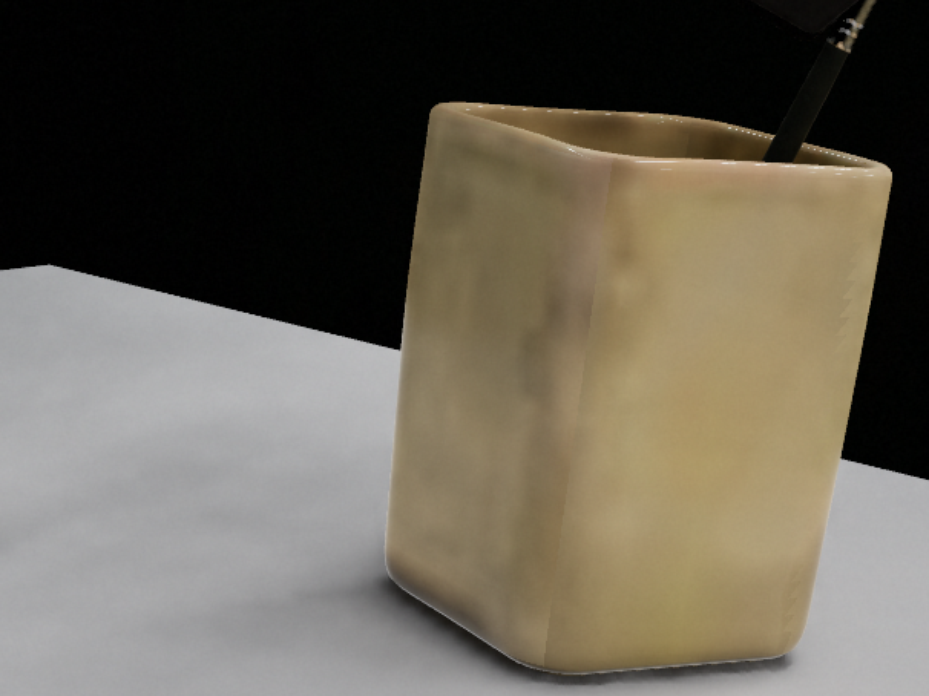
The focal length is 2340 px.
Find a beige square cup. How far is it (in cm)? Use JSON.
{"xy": [670, 413], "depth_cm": 47.0}
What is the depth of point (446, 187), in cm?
49.4
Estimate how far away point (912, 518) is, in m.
0.653
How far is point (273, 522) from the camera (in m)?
0.571
